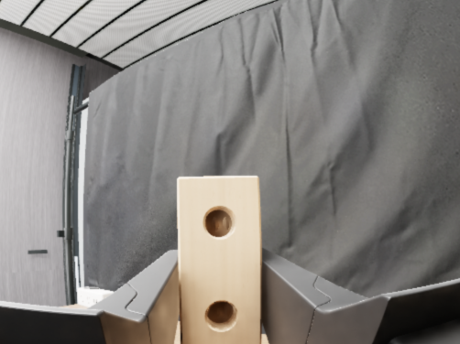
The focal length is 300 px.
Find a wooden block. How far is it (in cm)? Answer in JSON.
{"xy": [214, 225], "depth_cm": 10.0}
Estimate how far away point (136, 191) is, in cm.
87.9
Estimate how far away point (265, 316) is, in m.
0.09
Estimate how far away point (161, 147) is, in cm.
83.4
